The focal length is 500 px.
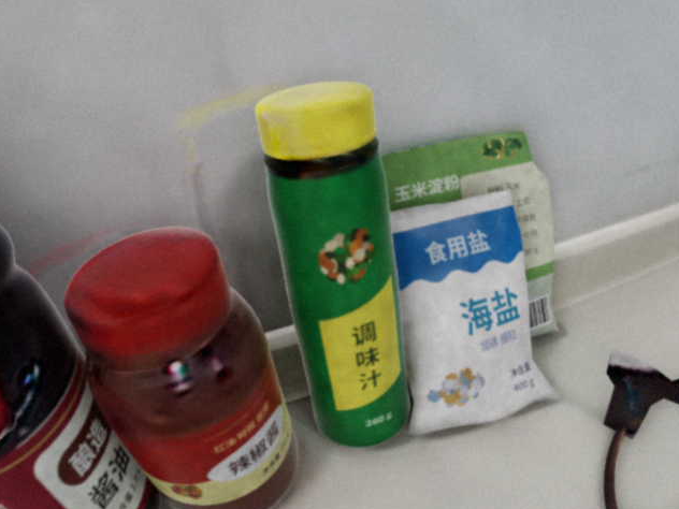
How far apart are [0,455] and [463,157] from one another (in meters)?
0.309

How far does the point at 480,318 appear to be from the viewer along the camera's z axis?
302 millimetres

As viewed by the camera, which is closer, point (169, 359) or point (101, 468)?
point (169, 359)

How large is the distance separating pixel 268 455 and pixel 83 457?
0.099 metres

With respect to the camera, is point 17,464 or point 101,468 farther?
point 101,468

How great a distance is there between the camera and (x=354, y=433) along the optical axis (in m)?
0.293

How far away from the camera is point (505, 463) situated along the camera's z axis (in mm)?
276

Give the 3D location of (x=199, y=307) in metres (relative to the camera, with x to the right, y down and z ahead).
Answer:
(-0.059, 0.022, 0.203)

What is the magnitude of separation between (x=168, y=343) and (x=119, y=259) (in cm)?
5.7

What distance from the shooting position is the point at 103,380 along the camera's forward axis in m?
0.206

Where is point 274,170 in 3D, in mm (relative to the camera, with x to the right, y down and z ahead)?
(-28, -37, 214)

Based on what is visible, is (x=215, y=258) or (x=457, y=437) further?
(x=457, y=437)

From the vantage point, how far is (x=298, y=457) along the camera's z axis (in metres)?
0.297

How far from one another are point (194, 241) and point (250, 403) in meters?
0.082

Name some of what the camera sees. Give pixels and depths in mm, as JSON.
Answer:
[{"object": "red lid chili sauce jar", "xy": [239, 441], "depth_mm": 229}, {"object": "metal pot support", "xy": [636, 395], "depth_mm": 255}]

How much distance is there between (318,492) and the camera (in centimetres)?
27.9

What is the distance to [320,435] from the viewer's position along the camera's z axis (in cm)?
31.6

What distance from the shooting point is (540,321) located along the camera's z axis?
0.353m
